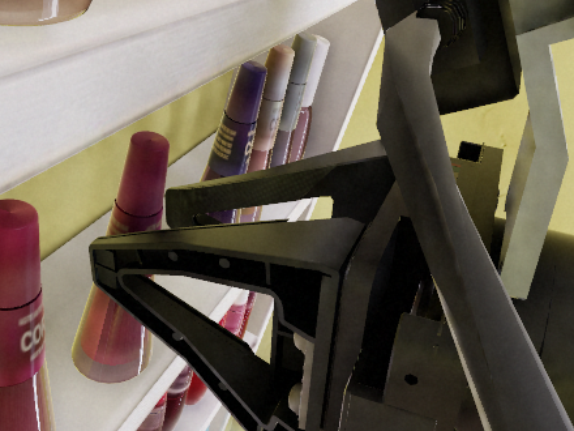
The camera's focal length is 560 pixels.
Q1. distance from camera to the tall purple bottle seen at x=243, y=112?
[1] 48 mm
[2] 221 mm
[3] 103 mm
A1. [2] 221 mm

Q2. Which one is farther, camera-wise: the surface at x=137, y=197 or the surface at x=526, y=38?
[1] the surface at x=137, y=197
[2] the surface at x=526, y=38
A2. [1] the surface at x=137, y=197

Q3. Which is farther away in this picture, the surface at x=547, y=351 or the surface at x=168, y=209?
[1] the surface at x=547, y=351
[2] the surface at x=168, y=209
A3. [2] the surface at x=168, y=209

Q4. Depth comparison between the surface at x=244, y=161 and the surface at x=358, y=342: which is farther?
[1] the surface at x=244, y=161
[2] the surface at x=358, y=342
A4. [1] the surface at x=244, y=161

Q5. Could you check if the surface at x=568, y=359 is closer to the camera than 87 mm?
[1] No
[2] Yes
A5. [1] No

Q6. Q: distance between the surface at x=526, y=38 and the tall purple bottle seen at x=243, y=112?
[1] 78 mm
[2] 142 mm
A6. [2] 142 mm

